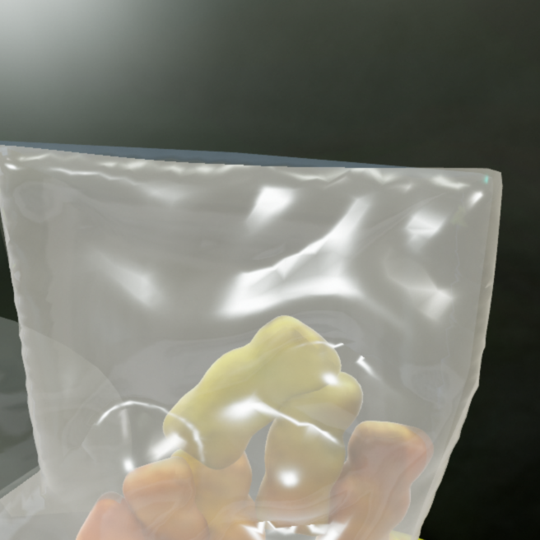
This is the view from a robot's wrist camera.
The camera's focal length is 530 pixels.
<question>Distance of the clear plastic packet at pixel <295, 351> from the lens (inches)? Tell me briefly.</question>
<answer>I'd estimate 3.0 inches.</answer>
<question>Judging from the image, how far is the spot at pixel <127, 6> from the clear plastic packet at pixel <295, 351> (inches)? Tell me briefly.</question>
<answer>Approximately 2.1 inches.</answer>
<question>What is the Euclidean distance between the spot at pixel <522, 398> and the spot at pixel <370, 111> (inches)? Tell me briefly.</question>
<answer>2.4 inches</answer>
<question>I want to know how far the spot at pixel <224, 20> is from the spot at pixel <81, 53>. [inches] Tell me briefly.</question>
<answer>Looks like 0.8 inches.</answer>
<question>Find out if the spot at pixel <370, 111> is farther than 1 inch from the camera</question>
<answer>Yes</answer>
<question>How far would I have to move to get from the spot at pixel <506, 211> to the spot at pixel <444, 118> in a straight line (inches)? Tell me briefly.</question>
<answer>Roughly 0.7 inches.</answer>
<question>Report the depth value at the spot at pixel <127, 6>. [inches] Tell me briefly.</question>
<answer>I'd say 3.0 inches.</answer>
